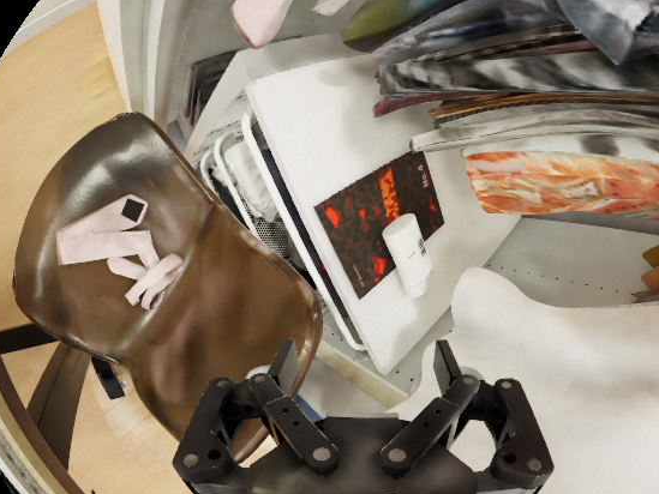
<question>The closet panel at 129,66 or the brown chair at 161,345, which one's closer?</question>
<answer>The closet panel</answer>
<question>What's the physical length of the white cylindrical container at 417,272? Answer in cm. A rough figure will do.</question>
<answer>12 centimeters</answer>
